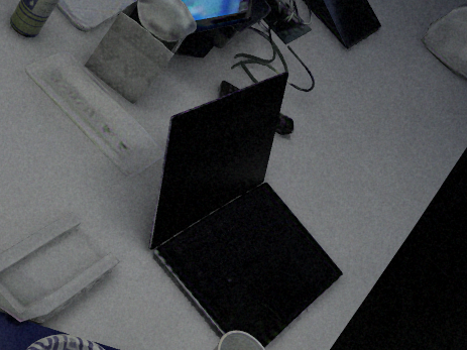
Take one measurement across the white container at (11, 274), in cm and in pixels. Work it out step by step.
Actual span: about 10.5 cm
Opposite edges: (20, 241), (61, 310)
Span in the image = sqrt((61 - 20)^2 + (310 - 241)^2) = 80 px
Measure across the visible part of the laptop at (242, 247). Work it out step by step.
Actual span: about 39.5 cm
Opposite edges: (203, 103), (268, 344)
Span in the image = sqrt((268 - 203)^2 + (344 - 103)^2) = 250 px
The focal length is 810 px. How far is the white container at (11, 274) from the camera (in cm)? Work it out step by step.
Distance = focal length * actual span / span in the image = 810 * 10.5 / 80 = 106.3 cm
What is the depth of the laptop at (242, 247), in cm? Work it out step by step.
Distance = focal length * actual span / span in the image = 810 * 39.5 / 250 = 128.0 cm
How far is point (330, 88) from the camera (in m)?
1.93
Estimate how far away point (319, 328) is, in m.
1.42
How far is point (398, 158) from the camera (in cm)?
195.5
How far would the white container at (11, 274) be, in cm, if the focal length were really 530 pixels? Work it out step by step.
Distance = focal length * actual span / span in the image = 530 * 10.5 / 80 = 69.6 cm
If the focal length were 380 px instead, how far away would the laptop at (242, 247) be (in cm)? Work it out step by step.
Distance = focal length * actual span / span in the image = 380 * 39.5 / 250 = 60.0 cm
